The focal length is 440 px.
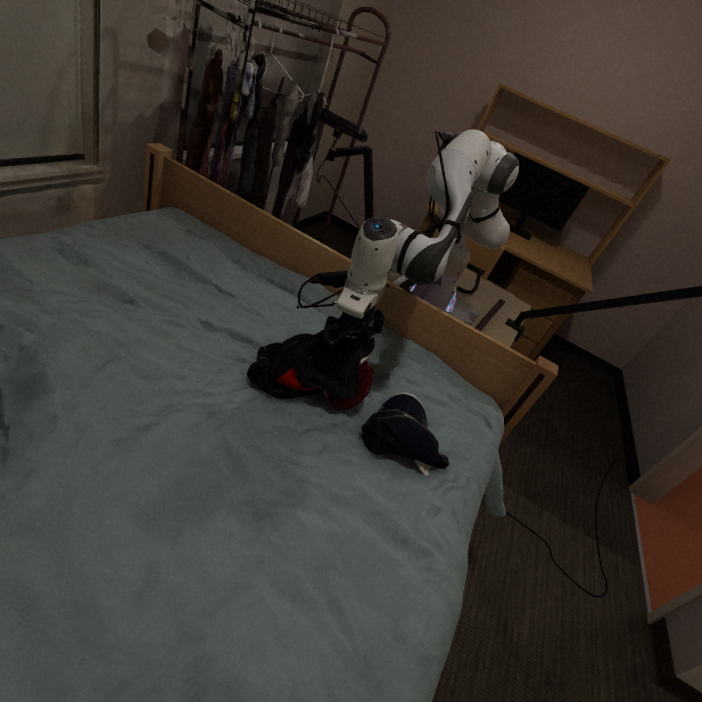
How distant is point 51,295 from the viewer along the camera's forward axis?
43.80 inches

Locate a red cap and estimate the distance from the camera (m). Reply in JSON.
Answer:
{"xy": [353, 403], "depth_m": 1.109}

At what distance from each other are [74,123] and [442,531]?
77.57 inches

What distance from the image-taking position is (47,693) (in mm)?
568

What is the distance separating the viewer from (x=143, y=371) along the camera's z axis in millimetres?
1021

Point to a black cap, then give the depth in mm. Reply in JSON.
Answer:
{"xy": [280, 363], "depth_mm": 1125}

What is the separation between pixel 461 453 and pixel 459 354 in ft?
1.268

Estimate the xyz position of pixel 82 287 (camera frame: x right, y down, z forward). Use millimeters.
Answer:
(-721, -171, 1189)

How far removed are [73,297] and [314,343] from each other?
0.635 m

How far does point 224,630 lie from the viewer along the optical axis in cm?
67.6

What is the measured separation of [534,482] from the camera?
240.0cm

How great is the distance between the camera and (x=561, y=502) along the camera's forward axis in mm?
2356

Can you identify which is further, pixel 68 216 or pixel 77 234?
pixel 68 216

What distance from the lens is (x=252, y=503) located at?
87.1cm

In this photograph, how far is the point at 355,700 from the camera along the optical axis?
2.180 feet

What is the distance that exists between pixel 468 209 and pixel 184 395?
30.42 inches

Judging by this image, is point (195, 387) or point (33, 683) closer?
point (33, 683)

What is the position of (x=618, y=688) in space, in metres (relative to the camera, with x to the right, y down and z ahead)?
(1.015, 1.282, 1.670)

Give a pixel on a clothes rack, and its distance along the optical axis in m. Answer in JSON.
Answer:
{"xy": [256, 183], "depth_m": 2.329}

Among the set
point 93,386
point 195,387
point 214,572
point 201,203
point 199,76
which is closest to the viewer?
point 214,572
